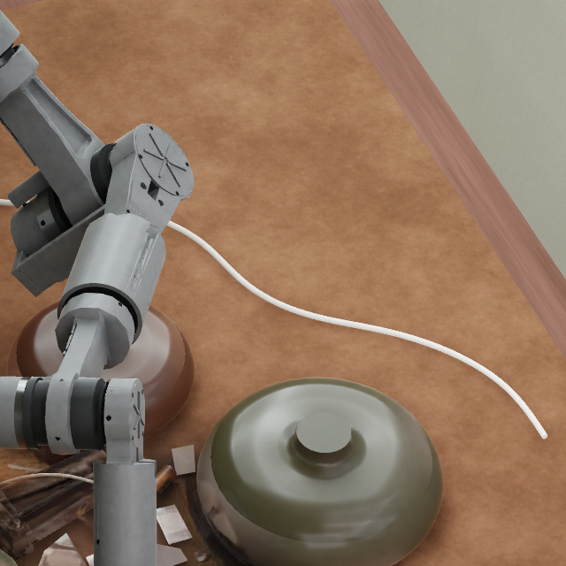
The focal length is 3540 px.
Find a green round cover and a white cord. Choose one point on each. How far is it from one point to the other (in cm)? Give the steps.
Green round cover: pixel (323, 499), depth: about 251.5 cm
White cord: pixel (368, 326), depth: about 269.6 cm
Offset in the image plane: about 12.4 cm
Depth offset = 269.6 - 251.5 = 18.1 cm
Total distance = sqrt(offset in the image plane^2 + depth offset^2) = sqrt(12.4^2 + 18.1^2) = 21.9 cm
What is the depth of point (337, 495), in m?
2.518
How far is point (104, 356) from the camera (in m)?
2.313
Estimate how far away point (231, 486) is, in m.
2.525
